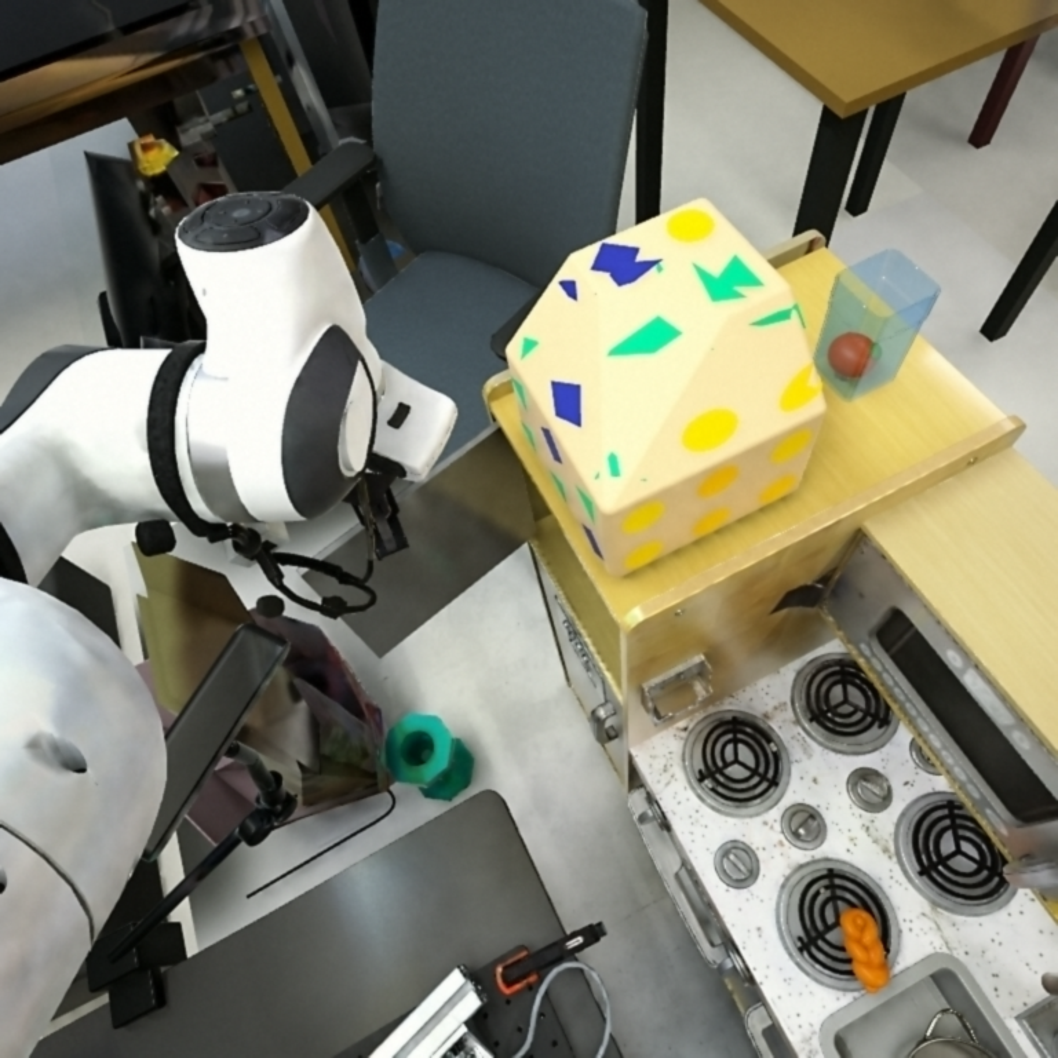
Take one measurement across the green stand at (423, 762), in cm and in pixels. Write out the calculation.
Actual size ≈ 12.6 cm
Edges: (399, 782), (454, 737)
Apparent size = √((454 − 399)² + (782 − 737)²) = 71 px
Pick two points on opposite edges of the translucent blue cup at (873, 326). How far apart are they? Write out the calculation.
Actual size ≈ 8.2 cm
Edges: (828, 302), (910, 347)
Apparent size = √((910 − 828)² + (347 − 302)²) = 94 px
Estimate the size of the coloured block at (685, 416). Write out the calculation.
Actual size ≈ 23.7 cm
Edges: (599, 242), (736, 519)
Apparent size = √((736 − 599)² + (519 − 242)²) = 309 px
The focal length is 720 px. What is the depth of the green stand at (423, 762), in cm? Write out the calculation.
Distance = focal length × actual size ÷ apparent size = 720 × 12.6 ÷ 71 = 127.8 cm
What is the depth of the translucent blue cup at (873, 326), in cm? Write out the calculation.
Distance = focal length × actual size ÷ apparent size = 720 × 8.2 ÷ 94 = 62.8 cm
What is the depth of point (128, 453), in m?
0.36
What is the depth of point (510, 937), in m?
0.75
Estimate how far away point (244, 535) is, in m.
0.43
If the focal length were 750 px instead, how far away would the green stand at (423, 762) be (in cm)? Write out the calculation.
Distance = focal length × actual size ÷ apparent size = 750 × 12.6 ÷ 71 = 133.1 cm
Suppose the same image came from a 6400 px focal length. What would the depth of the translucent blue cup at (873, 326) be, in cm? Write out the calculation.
Distance = focal length × actual size ÷ apparent size = 6400 × 8.2 ÷ 94 = 558.3 cm
